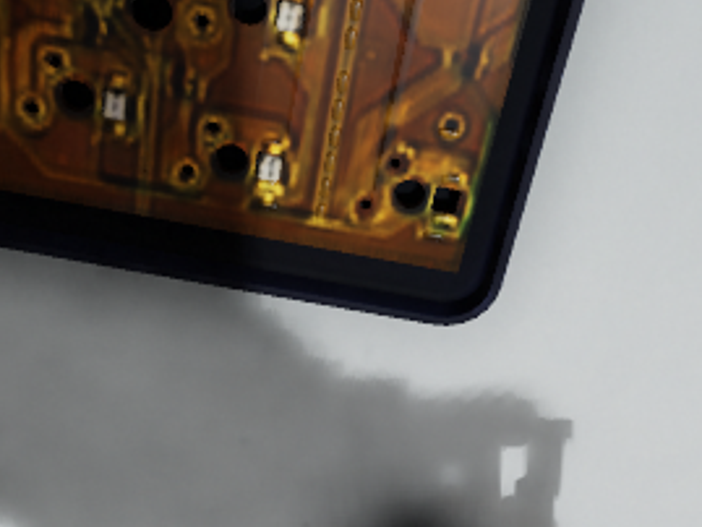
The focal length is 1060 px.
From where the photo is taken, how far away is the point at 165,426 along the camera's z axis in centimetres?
17.7

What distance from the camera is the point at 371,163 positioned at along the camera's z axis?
132 millimetres

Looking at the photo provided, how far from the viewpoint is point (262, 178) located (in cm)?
13.3

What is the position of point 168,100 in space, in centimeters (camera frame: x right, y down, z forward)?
(-2.2, -1.9, 12.9)

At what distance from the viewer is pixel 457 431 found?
0.178 m

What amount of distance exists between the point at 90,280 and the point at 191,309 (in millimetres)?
16

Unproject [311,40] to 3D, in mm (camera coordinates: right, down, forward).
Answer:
(-4, -26, 124)

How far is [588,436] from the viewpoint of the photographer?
0.586ft

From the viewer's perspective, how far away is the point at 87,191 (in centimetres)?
13.6

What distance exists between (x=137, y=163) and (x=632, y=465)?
10.2 centimetres

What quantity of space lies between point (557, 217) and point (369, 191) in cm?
3.7

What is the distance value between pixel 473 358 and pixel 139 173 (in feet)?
0.210

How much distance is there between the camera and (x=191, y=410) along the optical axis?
17.5cm

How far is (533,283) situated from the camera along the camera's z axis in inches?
6.41

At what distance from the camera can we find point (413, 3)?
0.398 ft

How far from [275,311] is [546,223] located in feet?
0.144

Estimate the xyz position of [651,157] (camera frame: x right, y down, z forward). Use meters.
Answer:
(0.043, -0.015, 0.152)
